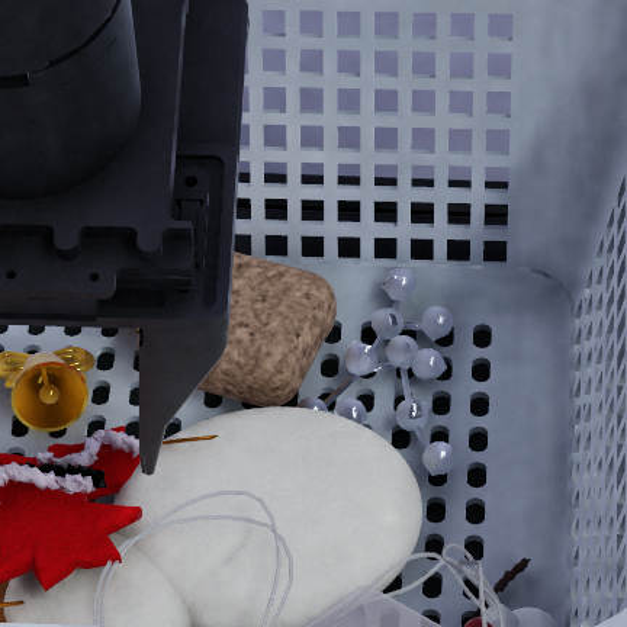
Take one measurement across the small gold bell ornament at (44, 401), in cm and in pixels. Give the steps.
Actual span ≈ 2.2 cm
Opposite edges: (41, 351), (46, 430)
Apparent span = √((46 - 41)² + (430 - 351)²) = 79 px
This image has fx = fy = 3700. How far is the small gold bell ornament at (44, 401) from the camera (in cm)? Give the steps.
Depth = focal length · actual span / apparent span = 3700 · 2.2 / 79 = 103.0 cm
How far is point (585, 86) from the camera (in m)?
1.00
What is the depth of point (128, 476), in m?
0.98
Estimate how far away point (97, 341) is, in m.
1.04
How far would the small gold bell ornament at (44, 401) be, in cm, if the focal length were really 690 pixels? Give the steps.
Depth = focal length · actual span / apparent span = 690 · 2.2 / 79 = 19.2 cm
